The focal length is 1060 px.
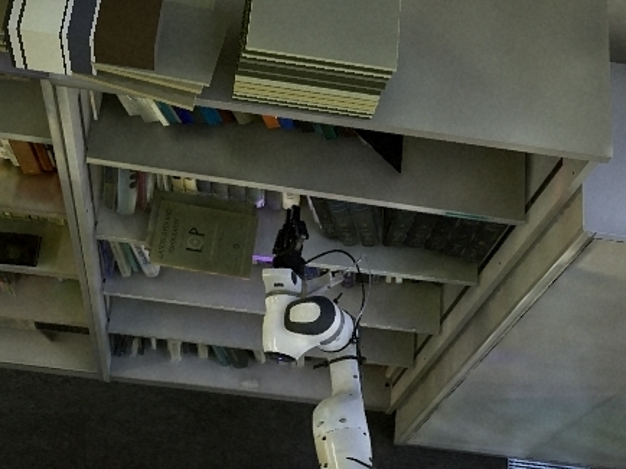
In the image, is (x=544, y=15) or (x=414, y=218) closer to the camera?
(x=544, y=15)

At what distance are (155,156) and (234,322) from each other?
1.14 meters

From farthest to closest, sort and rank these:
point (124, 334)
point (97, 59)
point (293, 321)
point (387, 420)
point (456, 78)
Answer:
point (387, 420)
point (124, 334)
point (293, 321)
point (456, 78)
point (97, 59)

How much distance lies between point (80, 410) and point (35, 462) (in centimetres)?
22.0

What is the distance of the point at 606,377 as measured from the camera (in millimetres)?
2826

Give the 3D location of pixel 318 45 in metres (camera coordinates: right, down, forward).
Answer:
(0.008, -0.304, 1.717)

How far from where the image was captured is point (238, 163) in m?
2.27

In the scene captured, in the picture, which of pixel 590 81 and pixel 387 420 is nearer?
pixel 590 81

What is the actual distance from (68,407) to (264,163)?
1668 mm

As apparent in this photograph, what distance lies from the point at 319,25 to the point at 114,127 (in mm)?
687

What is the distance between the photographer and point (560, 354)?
269.4 centimetres

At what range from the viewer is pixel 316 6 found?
1.75 meters

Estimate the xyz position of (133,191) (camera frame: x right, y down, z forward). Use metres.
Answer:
(-0.418, -0.101, 2.479)

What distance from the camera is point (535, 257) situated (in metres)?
2.33

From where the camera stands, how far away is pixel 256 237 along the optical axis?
101.05 inches

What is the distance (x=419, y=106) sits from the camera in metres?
1.90

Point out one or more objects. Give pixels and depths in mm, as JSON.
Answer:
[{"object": "dark volume", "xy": [342, 221], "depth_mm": 2506}, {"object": "thin book", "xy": [224, 241], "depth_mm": 2550}]

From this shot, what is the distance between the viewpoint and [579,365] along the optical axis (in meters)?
2.76
